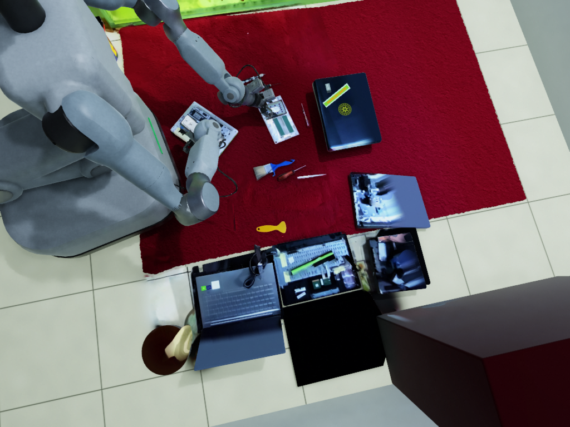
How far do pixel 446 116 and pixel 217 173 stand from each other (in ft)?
3.650

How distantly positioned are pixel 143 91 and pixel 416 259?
1.442 m

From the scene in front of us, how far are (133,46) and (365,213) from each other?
4.480 ft

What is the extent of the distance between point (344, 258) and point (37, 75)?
3.741 ft

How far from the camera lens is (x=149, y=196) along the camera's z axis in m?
1.131

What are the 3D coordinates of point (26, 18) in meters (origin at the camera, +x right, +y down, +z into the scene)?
(-0.496, -0.376, 0.609)

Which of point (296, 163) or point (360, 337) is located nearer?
point (360, 337)

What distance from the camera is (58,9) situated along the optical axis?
25.53 inches

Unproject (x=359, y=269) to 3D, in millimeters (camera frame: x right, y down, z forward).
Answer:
(316, 238, 1336)

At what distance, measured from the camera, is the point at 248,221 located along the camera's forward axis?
138.8cm

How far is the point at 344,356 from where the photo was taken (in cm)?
128.6

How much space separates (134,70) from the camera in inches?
59.67

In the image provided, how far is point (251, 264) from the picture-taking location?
1.348 meters

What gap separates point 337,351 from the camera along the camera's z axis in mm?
1289

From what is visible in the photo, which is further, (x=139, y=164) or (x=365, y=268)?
(x=365, y=268)

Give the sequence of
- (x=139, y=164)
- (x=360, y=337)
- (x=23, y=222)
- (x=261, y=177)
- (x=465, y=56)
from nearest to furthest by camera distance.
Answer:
(x=139, y=164), (x=23, y=222), (x=360, y=337), (x=261, y=177), (x=465, y=56)

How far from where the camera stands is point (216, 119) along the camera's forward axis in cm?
145.7

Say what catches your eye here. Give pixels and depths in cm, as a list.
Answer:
- open grey laptop (235, 321): 126.5 cm
- dark brown rounded container (165, 353): 118.7 cm
- silver cover panel (285, 129): 147.1 cm
- black panel (327, 348): 129.0 cm
